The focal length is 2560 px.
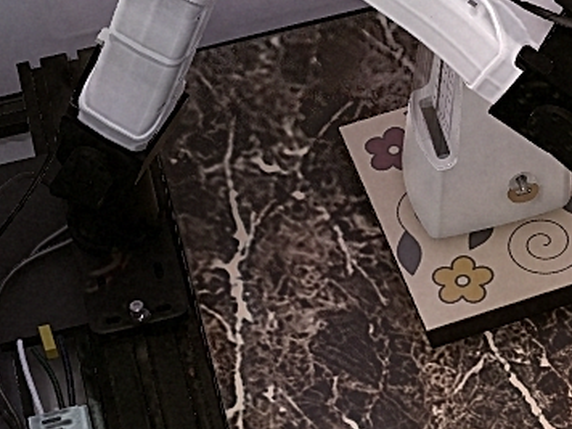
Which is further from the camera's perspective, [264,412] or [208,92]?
[208,92]

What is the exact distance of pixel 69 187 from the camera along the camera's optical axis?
1.76 metres

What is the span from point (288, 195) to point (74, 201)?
17.4cm

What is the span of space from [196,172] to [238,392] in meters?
0.21

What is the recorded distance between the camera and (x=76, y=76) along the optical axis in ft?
6.51

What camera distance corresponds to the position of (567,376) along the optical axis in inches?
68.17

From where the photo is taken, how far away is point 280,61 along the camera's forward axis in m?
1.96

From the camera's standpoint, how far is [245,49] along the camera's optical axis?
1968 millimetres

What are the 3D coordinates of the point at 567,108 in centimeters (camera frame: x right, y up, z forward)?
(16.3, 6.1, 147.7)

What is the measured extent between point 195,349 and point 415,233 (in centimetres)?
17.6

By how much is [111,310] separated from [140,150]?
0.449ft

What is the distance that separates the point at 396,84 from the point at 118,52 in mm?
332

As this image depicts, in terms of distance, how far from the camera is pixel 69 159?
174.1cm

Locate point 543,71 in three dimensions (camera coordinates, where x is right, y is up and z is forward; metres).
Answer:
(0.148, 0.082, 1.466)

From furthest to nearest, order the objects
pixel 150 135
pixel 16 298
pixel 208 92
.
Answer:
pixel 208 92
pixel 16 298
pixel 150 135

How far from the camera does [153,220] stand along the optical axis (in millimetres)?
1828

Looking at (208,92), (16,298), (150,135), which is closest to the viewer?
(150,135)

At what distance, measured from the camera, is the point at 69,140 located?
173.6 centimetres

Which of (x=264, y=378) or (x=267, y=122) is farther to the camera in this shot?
(x=267, y=122)

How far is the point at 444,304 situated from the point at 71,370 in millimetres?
264

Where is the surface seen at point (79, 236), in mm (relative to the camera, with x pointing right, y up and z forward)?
(-148, -16, 1830)

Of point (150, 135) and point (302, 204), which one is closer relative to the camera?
point (150, 135)

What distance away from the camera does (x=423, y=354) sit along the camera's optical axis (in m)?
1.76
